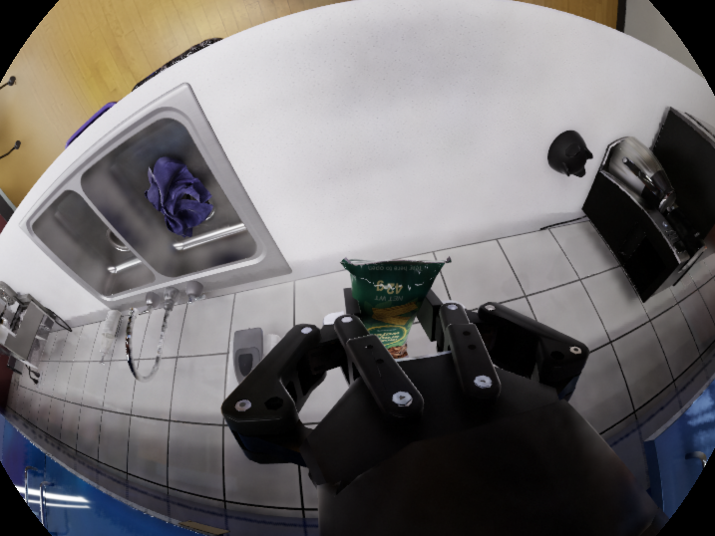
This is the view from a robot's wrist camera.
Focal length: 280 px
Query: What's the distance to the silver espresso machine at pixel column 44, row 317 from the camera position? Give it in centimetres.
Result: 71 cm
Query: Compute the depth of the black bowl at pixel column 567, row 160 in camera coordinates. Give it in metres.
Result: 0.47 m
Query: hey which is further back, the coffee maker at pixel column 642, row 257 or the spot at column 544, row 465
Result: the coffee maker at pixel column 642, row 257
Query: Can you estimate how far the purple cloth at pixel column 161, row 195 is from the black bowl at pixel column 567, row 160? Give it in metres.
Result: 0.98 m
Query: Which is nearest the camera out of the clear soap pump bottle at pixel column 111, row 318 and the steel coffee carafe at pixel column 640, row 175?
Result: the steel coffee carafe
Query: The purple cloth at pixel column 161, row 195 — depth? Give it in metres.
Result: 0.55 m
